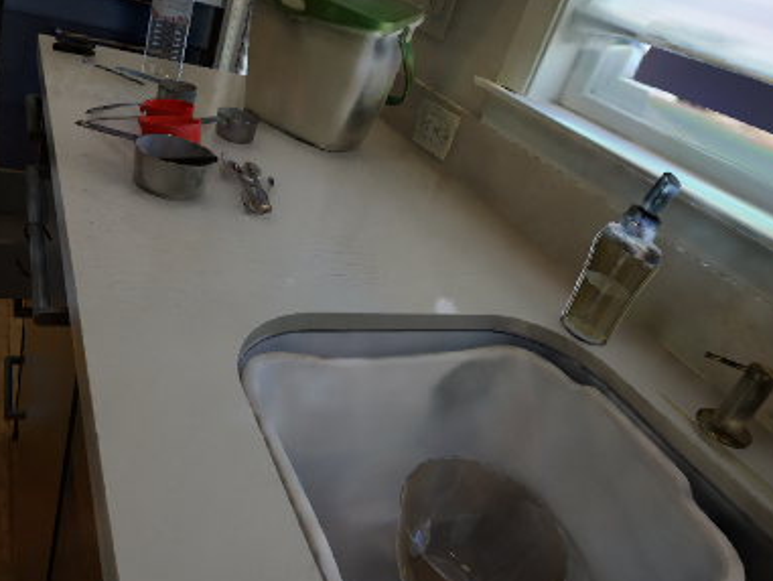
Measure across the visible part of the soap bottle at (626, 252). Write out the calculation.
Physical size ≈ 19.2 cm
Edge pixels: (582, 340), (667, 172)
Size in the image = √((667 - 582)² + (340 - 172)²) = 188 px
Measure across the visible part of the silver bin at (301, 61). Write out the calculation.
Physical size ≈ 27.0 cm
Edge pixels: (247, 47), (413, 77)
Size in the image = √((413 - 247)² + (77 - 47)²) = 169 px
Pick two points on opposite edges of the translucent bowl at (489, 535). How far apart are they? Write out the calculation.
Physical size ≈ 16.1 cm
Edge pixels: (395, 541), (561, 541)
Size in the image = 561 - 395 = 166 px
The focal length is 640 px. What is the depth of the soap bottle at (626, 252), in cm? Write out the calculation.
Depth = focal length × physical size / size in the image = 640 × 19.2 / 188 = 65.4 cm
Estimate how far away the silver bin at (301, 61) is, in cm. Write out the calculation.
Depth = focal length × physical size / size in the image = 640 × 27.0 / 169 = 102.2 cm
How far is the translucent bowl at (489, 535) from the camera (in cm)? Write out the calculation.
Depth = focal length × physical size / size in the image = 640 × 16.1 / 166 = 62.1 cm
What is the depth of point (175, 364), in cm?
46.1
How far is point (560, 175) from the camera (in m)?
0.894
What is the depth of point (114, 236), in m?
0.592
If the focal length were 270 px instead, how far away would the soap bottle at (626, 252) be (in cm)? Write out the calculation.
Depth = focal length × physical size / size in the image = 270 × 19.2 / 188 = 27.6 cm
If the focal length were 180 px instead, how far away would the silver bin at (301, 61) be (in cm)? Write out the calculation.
Depth = focal length × physical size / size in the image = 180 × 27.0 / 169 = 28.8 cm
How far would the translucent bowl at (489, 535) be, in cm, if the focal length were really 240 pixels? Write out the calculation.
Depth = focal length × physical size / size in the image = 240 × 16.1 / 166 = 23.3 cm
